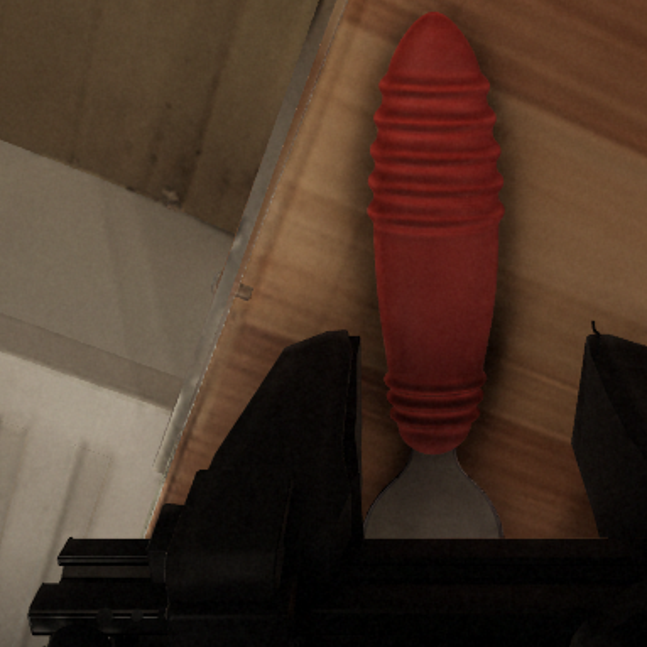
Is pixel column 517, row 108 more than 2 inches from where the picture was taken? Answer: Yes
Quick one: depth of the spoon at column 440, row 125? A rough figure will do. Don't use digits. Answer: Four inches
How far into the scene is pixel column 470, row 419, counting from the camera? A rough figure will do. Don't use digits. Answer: Five inches
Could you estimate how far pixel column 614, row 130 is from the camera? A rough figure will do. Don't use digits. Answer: Five inches
